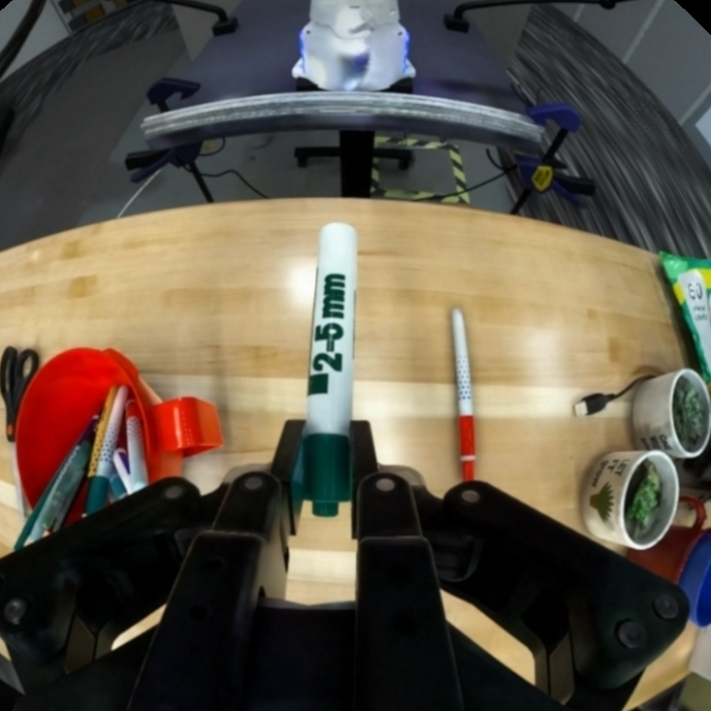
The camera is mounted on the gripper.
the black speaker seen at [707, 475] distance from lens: 195 mm
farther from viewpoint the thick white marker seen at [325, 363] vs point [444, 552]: The thick white marker seen at [325, 363]
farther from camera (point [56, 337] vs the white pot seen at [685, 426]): Point [56, 337]
